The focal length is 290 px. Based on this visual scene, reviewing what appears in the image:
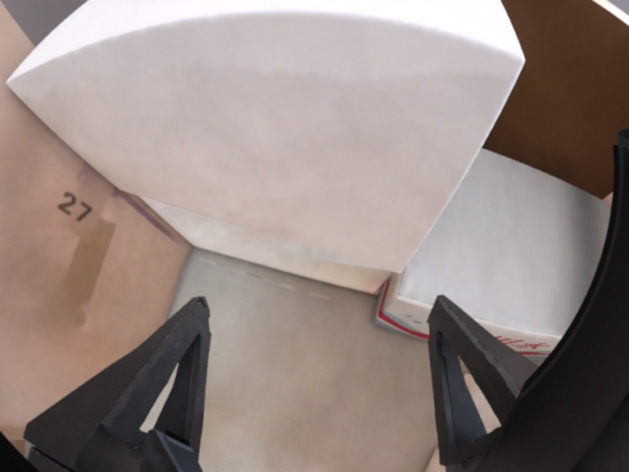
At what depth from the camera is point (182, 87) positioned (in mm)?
100

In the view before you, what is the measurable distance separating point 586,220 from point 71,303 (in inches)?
27.46

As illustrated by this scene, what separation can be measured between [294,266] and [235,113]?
1.070 feet

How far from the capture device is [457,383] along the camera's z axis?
0.287 feet

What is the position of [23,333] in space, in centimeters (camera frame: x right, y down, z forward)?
(-35.6, 11.9, 20.2)

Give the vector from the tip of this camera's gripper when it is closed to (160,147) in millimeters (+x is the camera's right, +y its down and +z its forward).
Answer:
(-101, -86, 53)

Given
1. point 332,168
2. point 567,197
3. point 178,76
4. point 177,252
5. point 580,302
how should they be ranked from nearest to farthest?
point 178,76, point 332,168, point 580,302, point 567,197, point 177,252

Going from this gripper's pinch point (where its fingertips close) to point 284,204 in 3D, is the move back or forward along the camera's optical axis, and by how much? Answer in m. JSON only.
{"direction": "forward", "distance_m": 0.076}

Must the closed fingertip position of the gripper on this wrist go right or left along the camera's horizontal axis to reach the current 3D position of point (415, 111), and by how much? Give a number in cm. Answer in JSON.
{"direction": "right", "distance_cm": 2.9}

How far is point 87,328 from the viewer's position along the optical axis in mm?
295

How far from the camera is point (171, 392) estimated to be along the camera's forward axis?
86 mm

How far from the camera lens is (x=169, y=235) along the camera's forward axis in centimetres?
44.1

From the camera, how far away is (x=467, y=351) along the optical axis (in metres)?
0.07

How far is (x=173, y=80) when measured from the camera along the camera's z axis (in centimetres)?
9.7

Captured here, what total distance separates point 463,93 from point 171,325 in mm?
114

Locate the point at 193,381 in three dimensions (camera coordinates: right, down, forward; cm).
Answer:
(-4.5, 5.4, 8.9)

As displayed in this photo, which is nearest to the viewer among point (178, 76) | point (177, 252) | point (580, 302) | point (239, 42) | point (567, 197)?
point (239, 42)

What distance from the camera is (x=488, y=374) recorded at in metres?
0.06

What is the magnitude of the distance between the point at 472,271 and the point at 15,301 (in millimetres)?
503

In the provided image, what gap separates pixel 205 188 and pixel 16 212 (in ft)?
0.74

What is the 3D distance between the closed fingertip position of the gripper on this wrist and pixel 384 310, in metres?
0.25

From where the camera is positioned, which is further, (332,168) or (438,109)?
(332,168)

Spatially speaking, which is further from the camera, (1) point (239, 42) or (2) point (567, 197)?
(2) point (567, 197)

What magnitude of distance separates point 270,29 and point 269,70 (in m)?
0.02

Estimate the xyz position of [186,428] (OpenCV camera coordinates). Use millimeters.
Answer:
(-46, 69, 79)

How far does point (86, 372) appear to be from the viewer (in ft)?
1.08

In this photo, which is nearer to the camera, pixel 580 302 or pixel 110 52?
pixel 110 52
